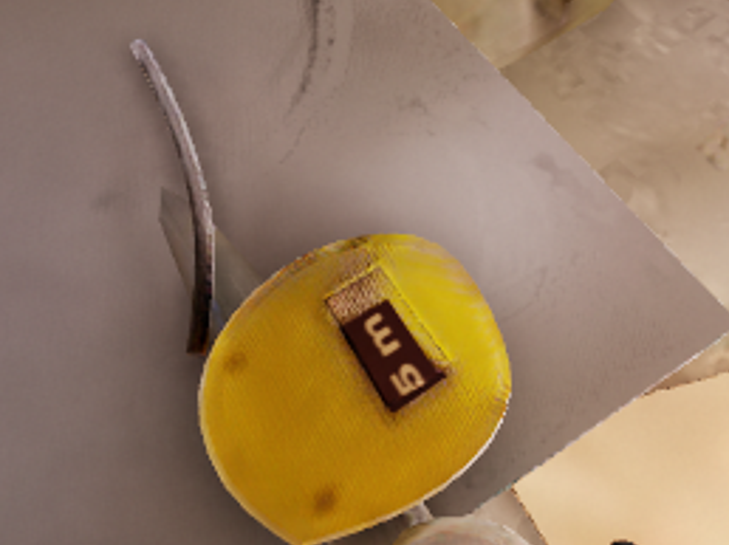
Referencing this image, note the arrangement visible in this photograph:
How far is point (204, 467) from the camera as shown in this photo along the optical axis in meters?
0.174

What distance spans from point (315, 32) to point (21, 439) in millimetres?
167

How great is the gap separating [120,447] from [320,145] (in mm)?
117

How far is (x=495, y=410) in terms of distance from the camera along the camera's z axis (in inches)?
6.13

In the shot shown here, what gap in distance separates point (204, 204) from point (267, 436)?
7.1cm

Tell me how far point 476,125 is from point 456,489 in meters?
0.127

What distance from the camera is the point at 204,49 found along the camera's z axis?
0.222 metres

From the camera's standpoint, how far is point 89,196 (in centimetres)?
20.0

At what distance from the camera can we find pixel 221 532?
16.9 cm

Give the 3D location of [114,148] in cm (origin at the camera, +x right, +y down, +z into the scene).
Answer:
(-8.4, -4.0, 20.6)

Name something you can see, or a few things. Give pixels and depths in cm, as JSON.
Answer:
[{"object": "yellow tape measure", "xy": [391, 405], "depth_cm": 14.9}]

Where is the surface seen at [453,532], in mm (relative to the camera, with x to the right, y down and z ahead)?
(22, 67, 153)

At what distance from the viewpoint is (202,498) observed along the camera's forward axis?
171 millimetres

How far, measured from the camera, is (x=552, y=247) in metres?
0.214

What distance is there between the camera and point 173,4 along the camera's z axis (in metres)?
0.227
